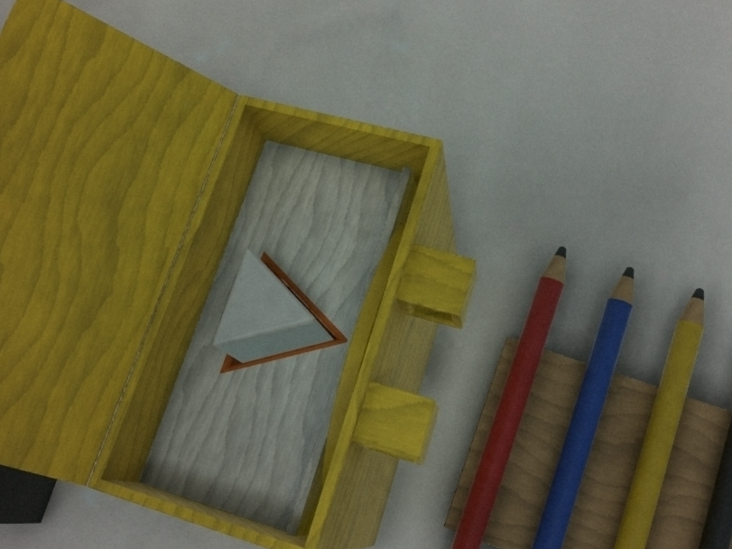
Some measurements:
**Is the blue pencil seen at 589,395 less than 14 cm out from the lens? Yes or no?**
no

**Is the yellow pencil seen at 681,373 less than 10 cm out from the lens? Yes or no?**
no

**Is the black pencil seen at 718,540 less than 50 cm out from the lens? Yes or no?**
yes

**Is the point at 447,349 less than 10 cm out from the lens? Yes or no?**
no

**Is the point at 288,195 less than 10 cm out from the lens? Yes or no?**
no

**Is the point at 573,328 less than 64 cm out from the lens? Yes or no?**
yes

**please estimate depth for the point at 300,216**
21.6 cm

